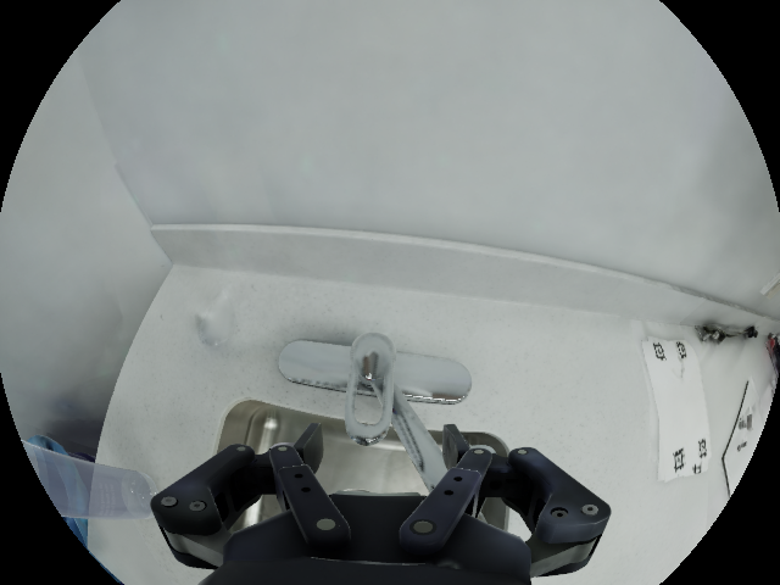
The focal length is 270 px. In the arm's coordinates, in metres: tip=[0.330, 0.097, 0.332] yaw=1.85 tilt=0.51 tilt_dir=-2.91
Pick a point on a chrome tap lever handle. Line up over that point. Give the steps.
Chrome tap lever handle: pixel (378, 362)
Where the gripper would land: (382, 452)
Error right in the picture ≈ -0.005 m
Error up in the picture ≈ 0.074 m
Picture right, in the arm's axes = (cos(yaw), sin(yaw)) = (cos(1.85), sin(1.85)) = (-0.276, 0.961)
Picture up, in the arm's axes = (-sin(yaw), cos(yaw)) = (-0.961, -0.276)
Move = error right · picture right + error up · picture up = -0.005 · (-0.276, 0.961) + 0.074 · (-0.961, -0.276) = (-0.070, -0.025) m
Goal = tip + move = (0.330, 0.097) + (-0.070, -0.025) = (0.260, 0.072) m
Length of the move = √((-0.070)² + (-0.025)²) = 0.074 m
Lined up to begin with (within 0.02 m)? 0.074 ≥ 0.02, so no
